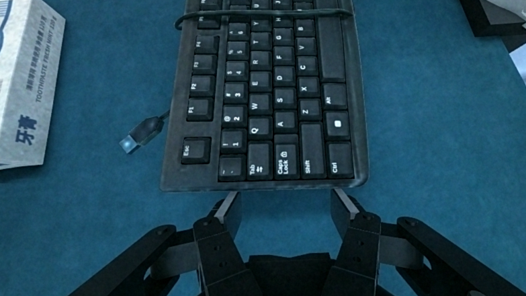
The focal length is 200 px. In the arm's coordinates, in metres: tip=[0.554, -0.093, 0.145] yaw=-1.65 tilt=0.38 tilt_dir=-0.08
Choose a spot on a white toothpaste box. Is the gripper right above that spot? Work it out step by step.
White toothpaste box: pixel (9, 31)
Where the gripper would land: (285, 199)
Gap right in the picture ≈ -0.286 m
Gap up in the picture ≈ 0.180 m
Picture right, in the arm's axes = (cos(yaw), sin(yaw)) = (cos(-1.65), sin(-1.65)) = (-0.079, -0.997)
Picture up, in the arm's axes = (-sin(yaw), cos(yaw)) = (0.997, -0.079)
Move = gap right × picture right + gap up × picture up = -0.286 × (-0.079, -0.997) + 0.180 × (0.997, -0.079) = (0.202, 0.271) m
Target = tip + move = (0.554, -0.093) + (0.202, 0.271) = (0.756, 0.178) m
Distance to move = √(0.202² + 0.271²) = 0.338 m
Lined up (within 0.02 m)? 0.338 ≥ 0.02, so no
